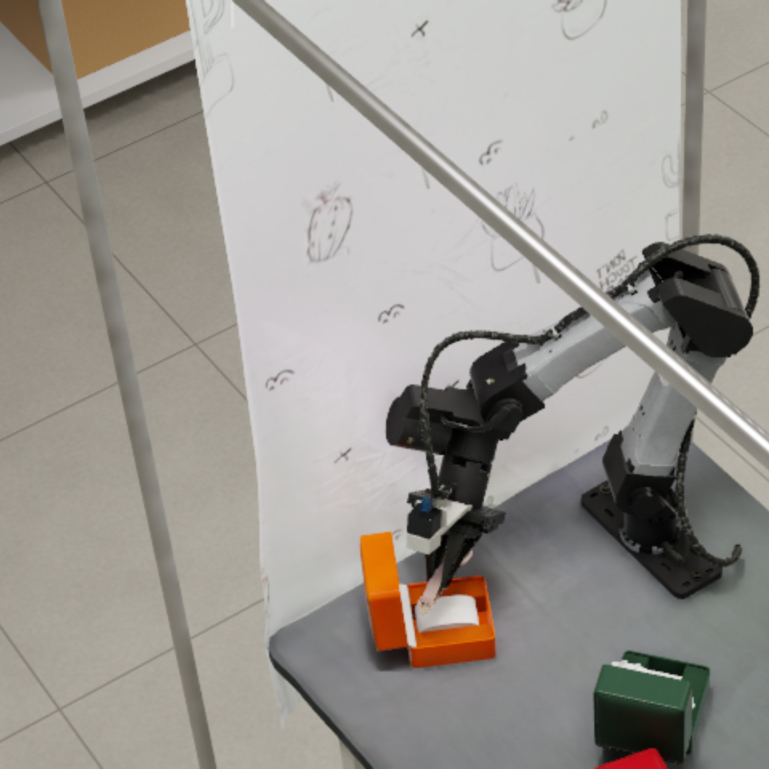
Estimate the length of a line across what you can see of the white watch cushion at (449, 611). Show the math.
Real span: about 7.1 cm
Edges: (414, 616), (475, 609)
Apparent span = sqrt((475 - 414)^2 + (616 - 609)^2) = 61 px
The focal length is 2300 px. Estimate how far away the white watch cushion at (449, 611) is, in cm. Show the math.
Distance = focal length * real span / apparent span = 2300 * 7.1 / 61 = 267.7 cm
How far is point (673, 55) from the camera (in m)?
2.570
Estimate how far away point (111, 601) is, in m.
3.791
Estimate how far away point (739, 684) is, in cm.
262.5
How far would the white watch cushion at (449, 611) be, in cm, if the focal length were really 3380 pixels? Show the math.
Distance = focal length * real span / apparent span = 3380 * 7.1 / 61 = 393.4 cm
